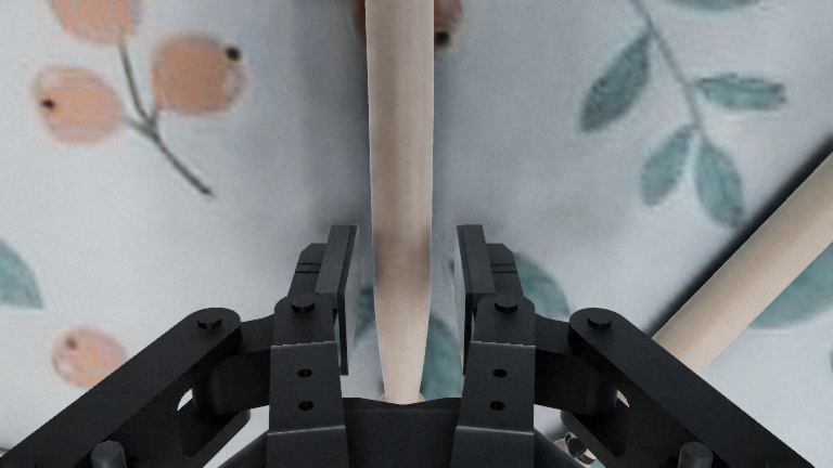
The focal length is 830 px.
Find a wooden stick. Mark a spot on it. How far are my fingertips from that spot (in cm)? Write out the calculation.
Where the fingertips would meet: pixel (406, 269), depth ≈ 21.2 cm
Wooden stick: pixel (786, 230), depth ≈ 21.1 cm
Ahead = object depth - fingertip depth = 21.1 - 21.2 = -0.1 cm
Right of the fingertips ≈ 9.7 cm
Down from the fingertips ≈ -1.0 cm
Total distance = √(ahead² + right² + down²) = √((-0.1)² + 9.7² + (-1.0)²) = 9.8 cm
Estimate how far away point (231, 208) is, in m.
0.222
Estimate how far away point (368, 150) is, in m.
0.214
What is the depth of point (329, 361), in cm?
14.7
